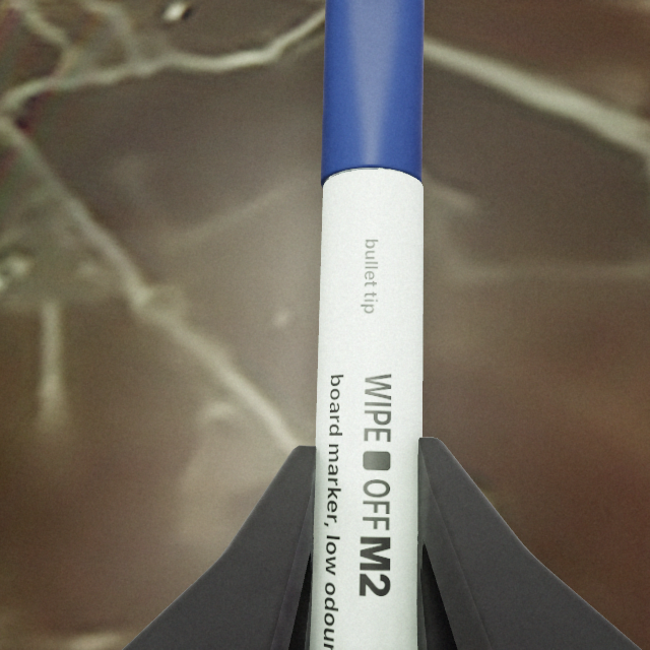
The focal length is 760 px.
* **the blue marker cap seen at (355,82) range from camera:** 0.11 m.
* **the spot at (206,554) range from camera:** 0.15 m.
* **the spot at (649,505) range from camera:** 0.15 m.
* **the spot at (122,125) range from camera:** 0.18 m.
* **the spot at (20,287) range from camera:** 0.16 m.
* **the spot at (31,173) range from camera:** 0.17 m.
